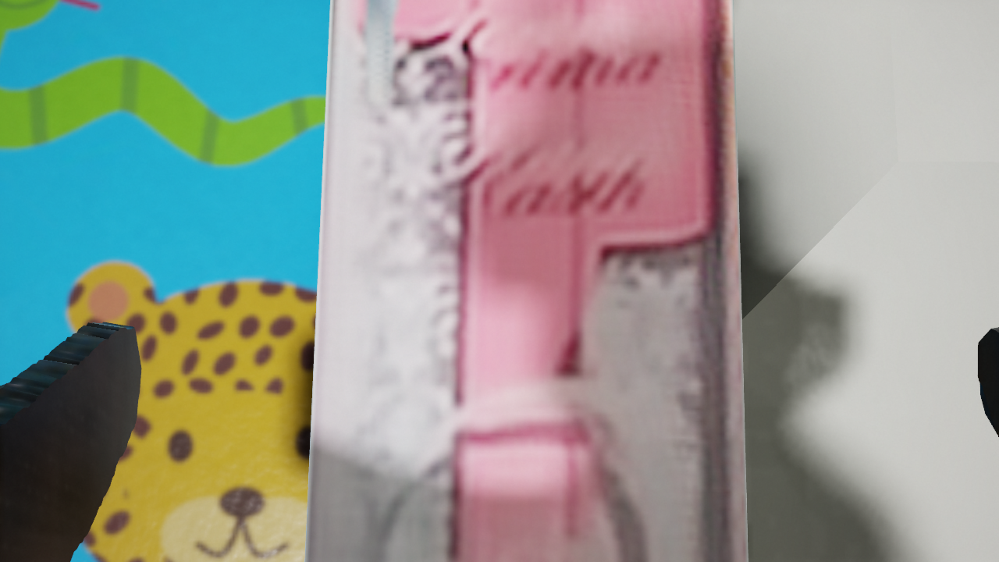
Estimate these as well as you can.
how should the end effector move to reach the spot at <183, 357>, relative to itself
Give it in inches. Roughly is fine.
3 left, then 2 down, then 5 forward
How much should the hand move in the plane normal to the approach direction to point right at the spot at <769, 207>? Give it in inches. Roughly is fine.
4 right, then 3 down
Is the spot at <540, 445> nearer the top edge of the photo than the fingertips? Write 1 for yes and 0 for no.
0
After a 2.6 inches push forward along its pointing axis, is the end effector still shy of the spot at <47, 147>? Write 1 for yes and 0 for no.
1
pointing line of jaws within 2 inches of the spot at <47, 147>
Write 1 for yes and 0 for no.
0
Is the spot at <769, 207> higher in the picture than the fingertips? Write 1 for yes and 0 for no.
1
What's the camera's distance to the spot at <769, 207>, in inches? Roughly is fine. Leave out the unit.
20
